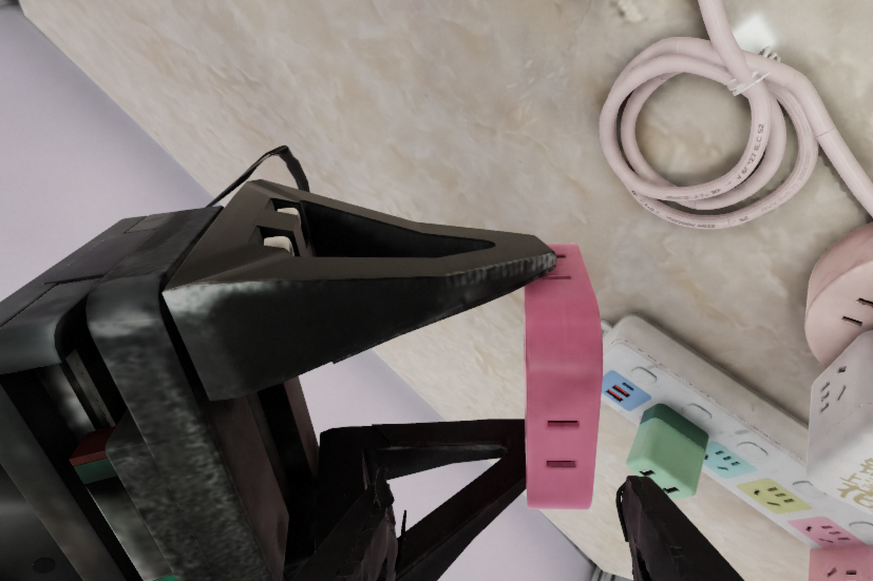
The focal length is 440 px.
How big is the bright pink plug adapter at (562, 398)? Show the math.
Physical size ≈ 6.9 cm
Edge pixels: (561, 243), (564, 509)
Size in the image = √((564 - 561)² + (509 - 243)²) = 266 px
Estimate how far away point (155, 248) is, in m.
0.075
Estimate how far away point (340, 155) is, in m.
0.375
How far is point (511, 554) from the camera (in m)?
0.683
